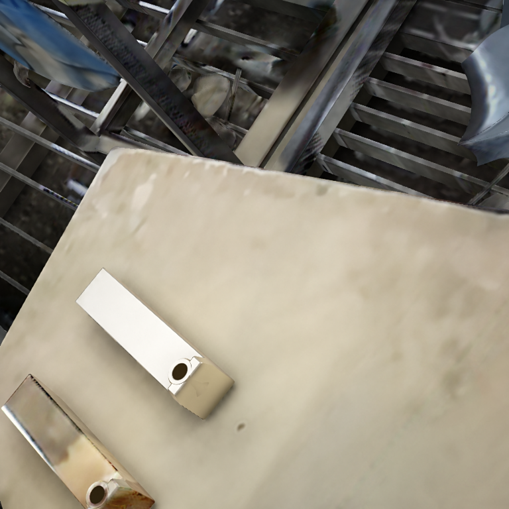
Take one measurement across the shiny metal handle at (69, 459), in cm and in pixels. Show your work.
True size ≈ 3.1 cm
Edge pixels: (55, 473), (95, 436)
Size in the image = √((95 − 55)² + (473 − 436)²) = 54 px
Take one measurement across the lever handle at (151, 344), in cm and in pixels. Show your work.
True size ≈ 2.9 cm
Edge pixels: (137, 361), (170, 324)
Size in the image = √((170 − 137)² + (361 − 324)²) = 50 px
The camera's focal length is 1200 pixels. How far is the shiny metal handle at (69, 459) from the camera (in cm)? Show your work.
Depth = focal length × true size ÷ size in the image = 1200 × 3.1 ÷ 54 = 68.9 cm
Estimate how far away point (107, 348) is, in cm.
71.4
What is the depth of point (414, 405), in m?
0.584
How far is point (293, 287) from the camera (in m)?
0.660
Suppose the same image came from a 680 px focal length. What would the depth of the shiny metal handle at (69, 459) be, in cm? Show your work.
Depth = focal length × true size ÷ size in the image = 680 × 3.1 ÷ 54 = 39.0 cm
